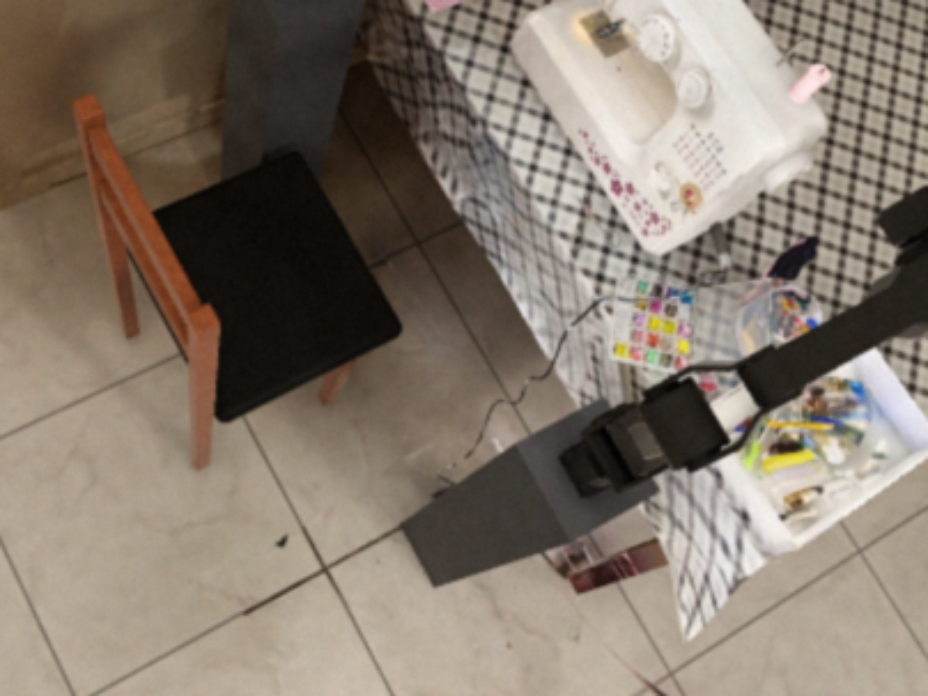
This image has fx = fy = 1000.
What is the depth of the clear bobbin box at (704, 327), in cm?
121.5
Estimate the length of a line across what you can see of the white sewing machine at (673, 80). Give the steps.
Physical size ≈ 28.6 cm
Opposite edges: (575, 146), (760, 24)
Size in pixels = sqrt((760 - 575)^2 + (146 - 24)^2) = 222 px
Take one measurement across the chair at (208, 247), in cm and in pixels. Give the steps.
Physical size ≈ 41.0 cm
Opposite edges: (115, 297), (322, 188)
Size in pixels = sqrt((322 - 115)^2 + (297 - 188)^2) = 234 px
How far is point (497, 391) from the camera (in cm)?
208.5
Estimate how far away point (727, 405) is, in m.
1.313
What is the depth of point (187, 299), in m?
1.171
